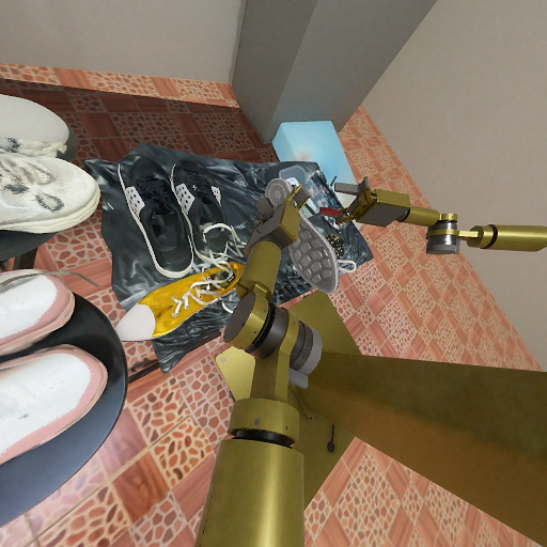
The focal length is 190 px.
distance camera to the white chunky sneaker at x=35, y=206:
31.2 centimeters.
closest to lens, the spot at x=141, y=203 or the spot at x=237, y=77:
The spot at x=141, y=203.
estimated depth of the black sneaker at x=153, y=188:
42.5 centimeters.
